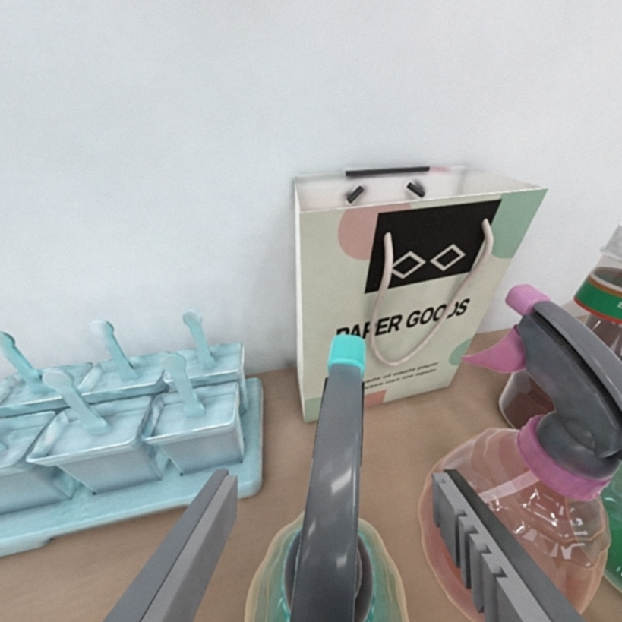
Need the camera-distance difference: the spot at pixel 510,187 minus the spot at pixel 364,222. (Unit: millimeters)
51
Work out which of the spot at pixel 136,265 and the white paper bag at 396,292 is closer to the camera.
white paper bag at 396,292
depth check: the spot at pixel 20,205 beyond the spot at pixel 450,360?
No.
